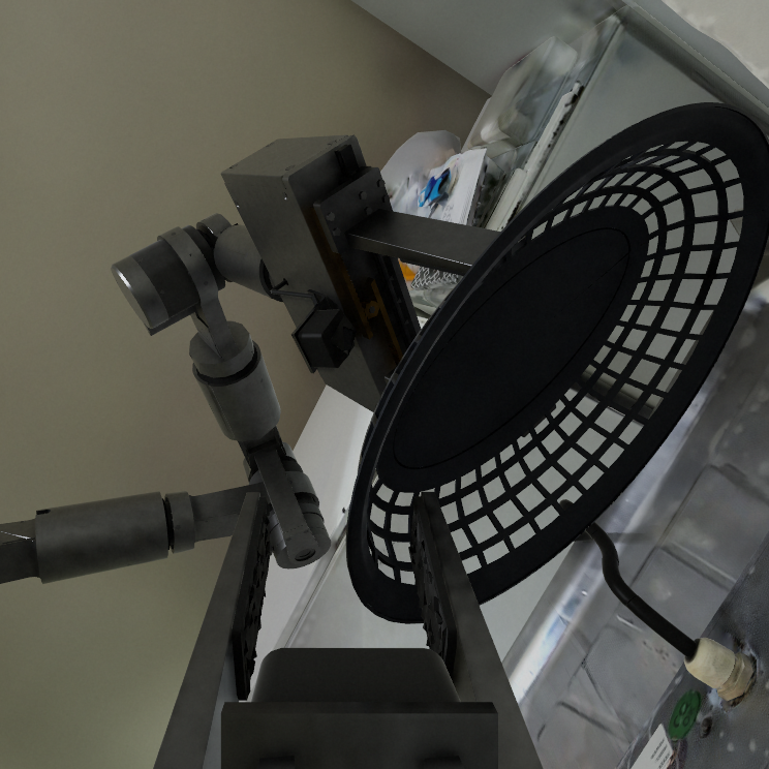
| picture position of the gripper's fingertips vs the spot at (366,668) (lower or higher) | higher |
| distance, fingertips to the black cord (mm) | 218 |
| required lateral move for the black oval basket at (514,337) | right |
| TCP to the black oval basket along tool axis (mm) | 79 |
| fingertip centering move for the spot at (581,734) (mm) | 196 to the right, 318 down |
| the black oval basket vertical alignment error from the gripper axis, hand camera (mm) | 35 up |
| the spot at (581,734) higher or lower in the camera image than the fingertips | lower |
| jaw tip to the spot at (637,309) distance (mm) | 190 |
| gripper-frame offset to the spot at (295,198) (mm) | 20 to the left, 85 up, 141 forward |
